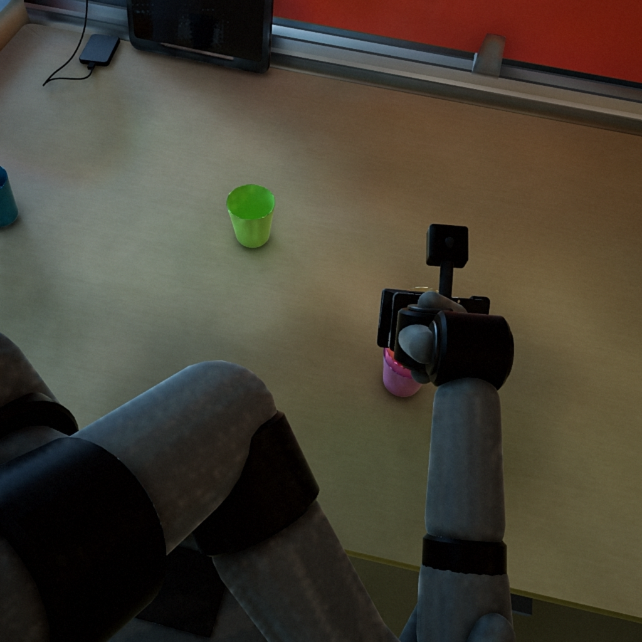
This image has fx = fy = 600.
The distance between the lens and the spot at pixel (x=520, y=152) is 118.4 centimetres.
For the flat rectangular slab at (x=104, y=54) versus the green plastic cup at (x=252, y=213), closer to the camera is the green plastic cup.
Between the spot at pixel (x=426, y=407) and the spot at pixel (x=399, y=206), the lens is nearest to the spot at pixel (x=426, y=407).
